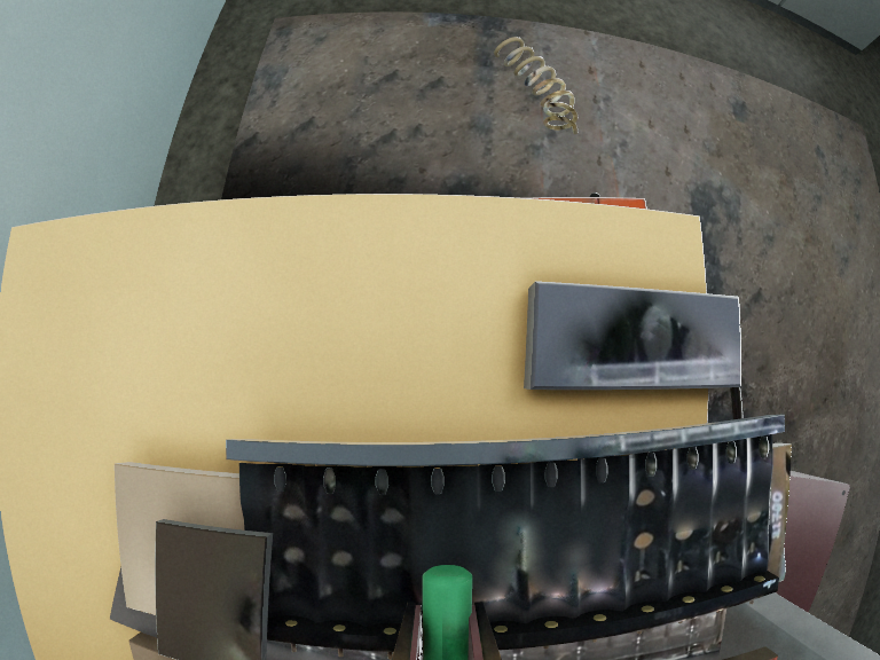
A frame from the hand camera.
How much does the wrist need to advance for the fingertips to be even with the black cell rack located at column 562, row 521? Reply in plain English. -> Still 39 millimeters.
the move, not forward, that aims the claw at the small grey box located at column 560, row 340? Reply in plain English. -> I'd say 59 millimeters right and 123 millimeters up.
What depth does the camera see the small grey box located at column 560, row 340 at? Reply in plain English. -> It's 222 millimeters away.
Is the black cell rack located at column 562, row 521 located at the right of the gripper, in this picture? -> yep
